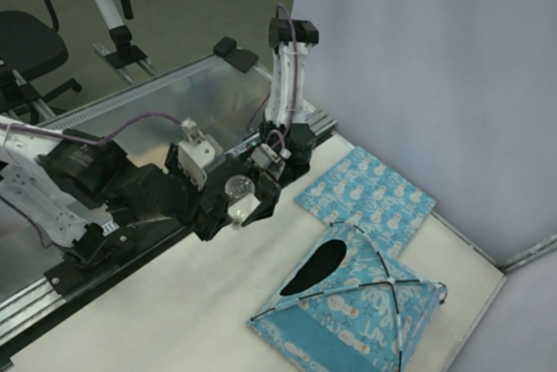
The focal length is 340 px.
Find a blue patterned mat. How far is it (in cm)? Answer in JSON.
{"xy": [371, 183], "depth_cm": 112.6}
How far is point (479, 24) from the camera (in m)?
0.784
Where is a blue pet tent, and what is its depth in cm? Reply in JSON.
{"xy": [365, 313], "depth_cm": 66.3}
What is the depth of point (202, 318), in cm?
83.5
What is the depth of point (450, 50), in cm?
85.8
